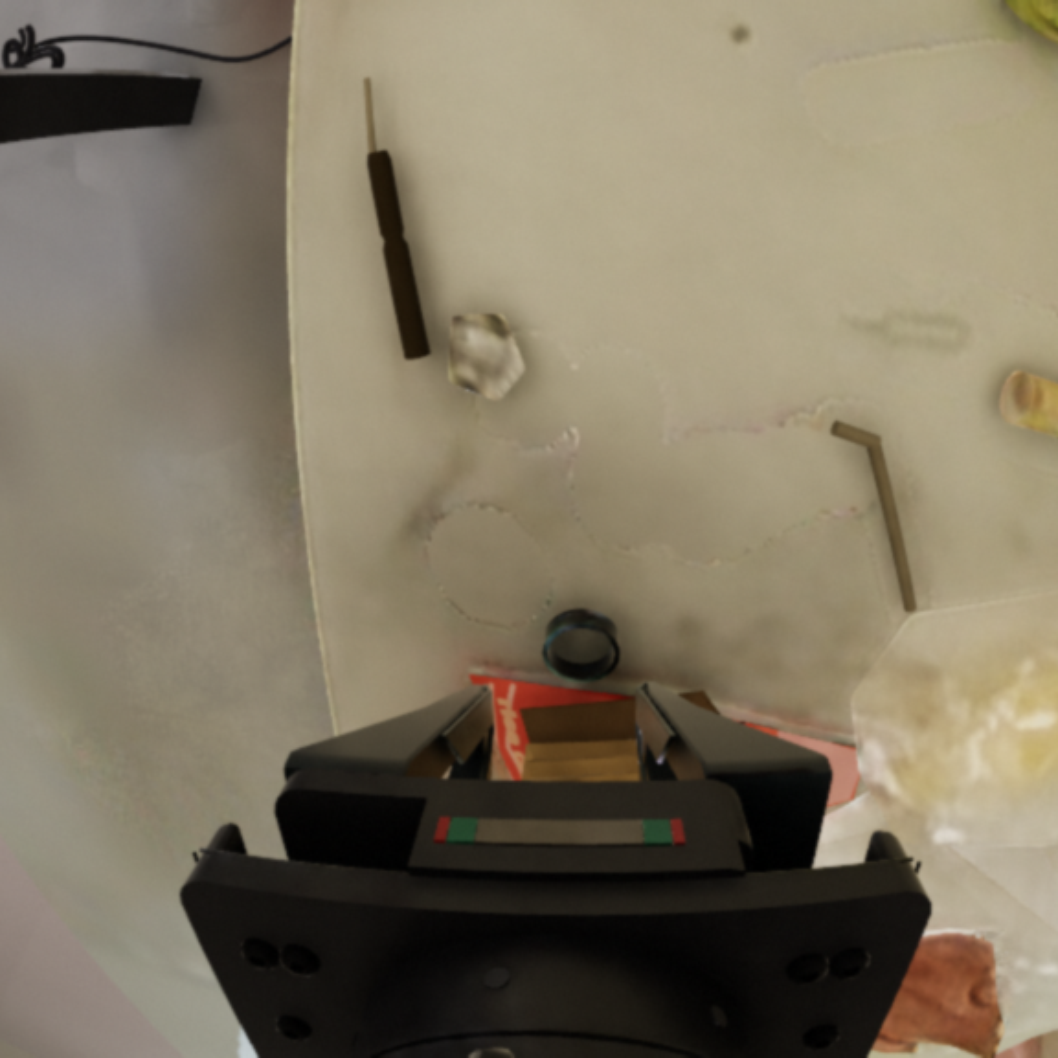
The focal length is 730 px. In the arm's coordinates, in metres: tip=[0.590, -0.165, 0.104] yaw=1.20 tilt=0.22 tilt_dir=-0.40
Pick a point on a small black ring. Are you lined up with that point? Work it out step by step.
Small black ring: at (588, 621)
Spot straight below the gripper: (570, 640)
Gap right in the image: about 0.005 m
Gap up in the image: about 0.012 m
Image right, in the arm's axes = (cos(yaw), sin(yaw)) = (cos(1.20), sin(1.20)) = (0.362, 0.932)
Image up, in the arm's axes = (-sin(yaw), cos(yaw)) = (-0.932, 0.362)
Move = gap right * image right + gap up * image up = 0.005 * (0.362, 0.932) + 0.012 * (-0.932, 0.362) = (-0.009, 0.009) m
New position = tip + move = (0.590, -0.165) + (-0.009, 0.009) = (0.581, -0.156) m
Distance to move = sqrt((-0.009)^2 + 0.009^2) = 0.013 m
Lined up (within 0.02 m)? 0.013 < 0.02, so yes
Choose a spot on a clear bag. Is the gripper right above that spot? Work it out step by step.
Clear bag: at (1016, 706)
Spot straight below the gripper: (570, 640)
Gap right in the image: about 0.140 m
Gap up in the image: about -0.015 m
Image right, in the arm's axes = (cos(yaw), sin(yaw)) = (cos(1.20), sin(1.20)) = (0.362, 0.932)
Image up, in the arm's axes = (-sin(yaw), cos(yaw)) = (-0.932, 0.362)
Move = gap right * image right + gap up * image up = 0.140 * (0.362, 0.932) + (-0.015) * (-0.932, 0.362) = (0.065, 0.125) m
New position = tip + move = (0.590, -0.165) + (0.065, 0.125) = (0.655, -0.040) m
Distance to move = sqrt(0.065^2 + 0.125^2) = 0.141 m
Lined up (within 0.02 m)? 0.141 >= 0.02, so no
